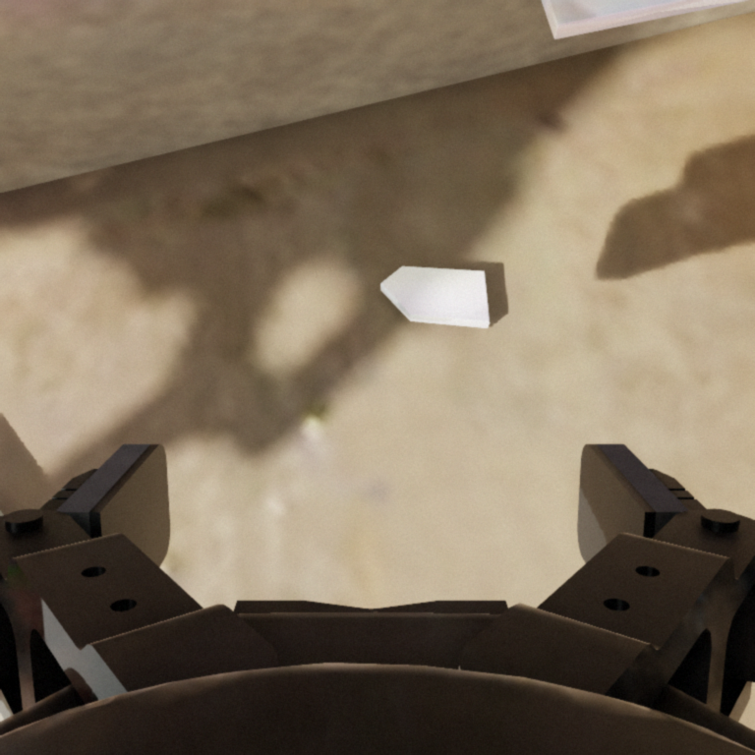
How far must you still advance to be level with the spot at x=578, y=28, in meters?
roughly 0.051 m
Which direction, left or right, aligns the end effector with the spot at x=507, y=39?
right
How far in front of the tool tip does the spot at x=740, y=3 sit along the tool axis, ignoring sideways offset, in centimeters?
roughly 16.8 cm
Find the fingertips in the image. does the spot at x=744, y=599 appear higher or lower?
lower
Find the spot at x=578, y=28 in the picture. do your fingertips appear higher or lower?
lower
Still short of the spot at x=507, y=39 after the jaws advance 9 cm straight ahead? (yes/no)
yes
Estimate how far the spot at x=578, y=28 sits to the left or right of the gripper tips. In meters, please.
0.047 m to the right
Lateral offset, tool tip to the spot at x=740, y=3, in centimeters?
13.1 cm to the right
